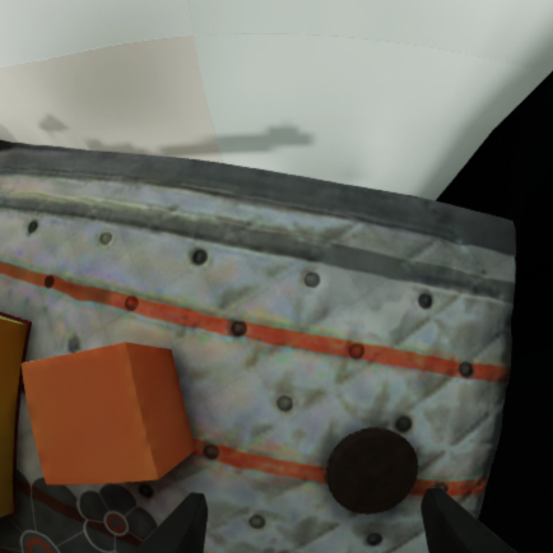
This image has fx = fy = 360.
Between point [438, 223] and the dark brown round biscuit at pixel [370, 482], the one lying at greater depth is point [438, 223].
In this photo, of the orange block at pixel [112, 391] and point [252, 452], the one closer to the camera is the orange block at pixel [112, 391].
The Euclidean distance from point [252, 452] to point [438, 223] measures 0.17 m.
